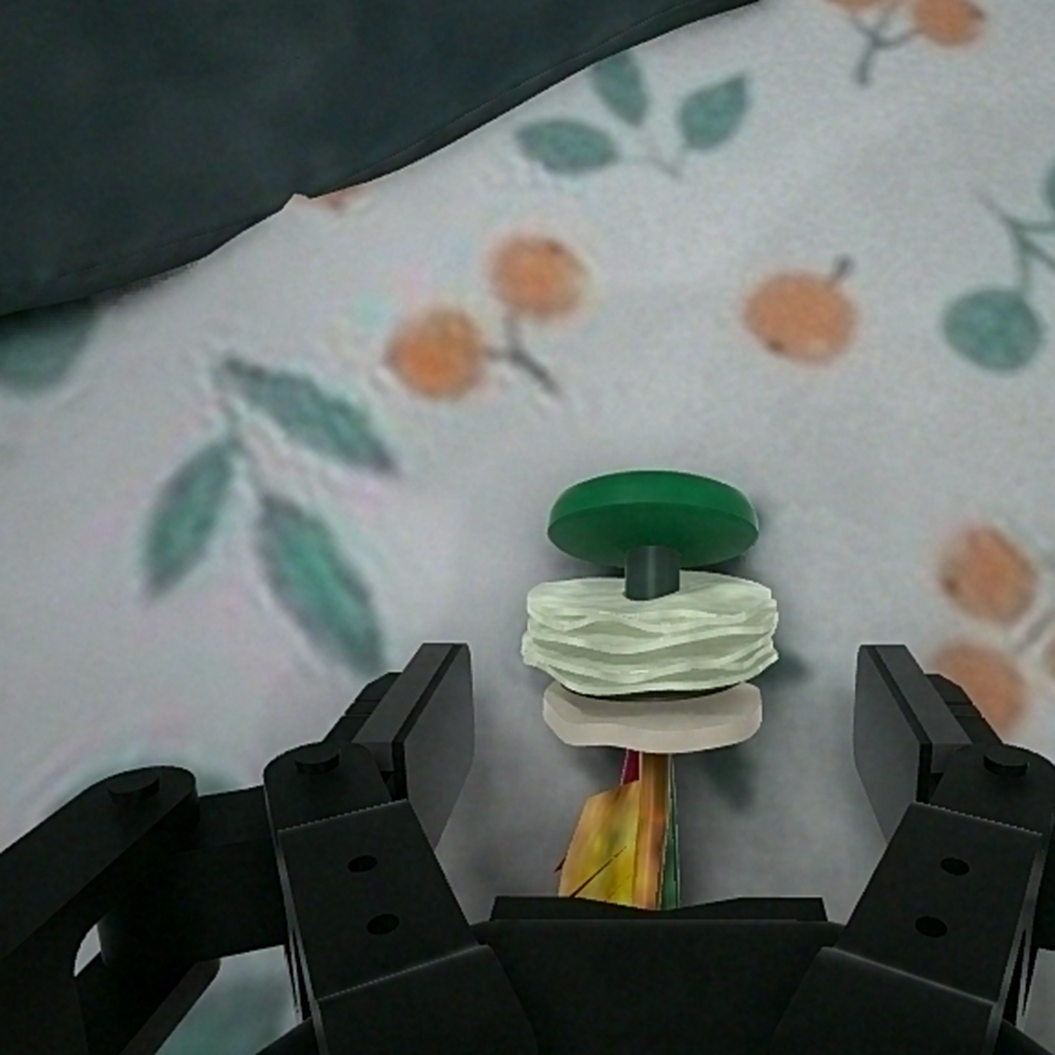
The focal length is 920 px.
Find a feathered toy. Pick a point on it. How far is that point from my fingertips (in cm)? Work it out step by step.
Where the fingertips would meet: pixel (663, 699), depth: about 15.3 cm
Feathered toy: pixel (669, 660), depth: about 13.9 cm
Forward = object depth - fingertip depth = 13.9 - 15.3 = -1.4 cm
Right of the fingertips: about 0.1 cm
Down from the fingertips: about -0.9 cm
Straight-line distance = sqrt(forward^2 + right^2 + down^2) = sqrt((-1.4)^2 + 0.1^2 + (-0.9)^2) = 1.7 cm
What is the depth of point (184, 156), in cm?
20.6
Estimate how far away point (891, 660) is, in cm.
14.1
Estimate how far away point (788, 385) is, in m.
0.198
